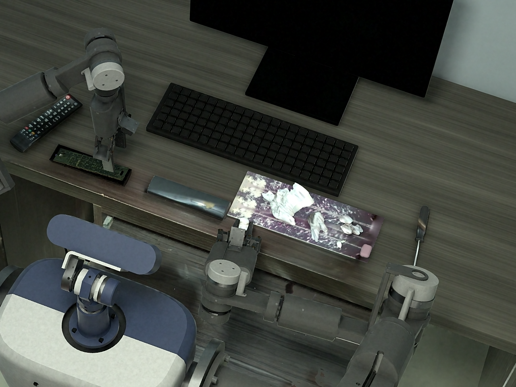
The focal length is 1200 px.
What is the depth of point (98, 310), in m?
1.663
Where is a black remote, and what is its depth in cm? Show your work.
Location: (64, 111)
Edge pixels: (14, 147), (76, 98)
Apparent size = sqrt((76 - 14)**2 + (147 - 98)**2) = 79 px
Real size ~ 17.7 cm
Distance from the camera = focal length * real size / apparent size = 1200 * 17.7 / 79 = 268.9 cm
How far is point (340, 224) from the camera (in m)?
2.482
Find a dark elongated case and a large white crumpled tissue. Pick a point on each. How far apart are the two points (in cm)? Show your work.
Dark elongated case: at (192, 201), depth ~ 247.3 cm
Large white crumpled tissue: at (283, 204), depth ~ 247.7 cm
Offset in the image plane ~ 18.8 cm
Depth offset = 247.7 - 247.3 = 0.4 cm
Straight-line distance = sqrt(offset in the image plane**2 + depth offset**2) = sqrt(18.8**2 + 0.4**2) = 18.8 cm
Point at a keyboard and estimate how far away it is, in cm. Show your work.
Location: (200, 122)
Edge pixels: (157, 105), (349, 171)
Apparent size = sqrt((349 - 157)**2 + (171 - 105)**2) = 203 px
Real size ~ 43.8 cm
Distance from the camera = focal length * real size / apparent size = 1200 * 43.8 / 203 = 258.9 cm
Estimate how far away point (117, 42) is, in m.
2.724
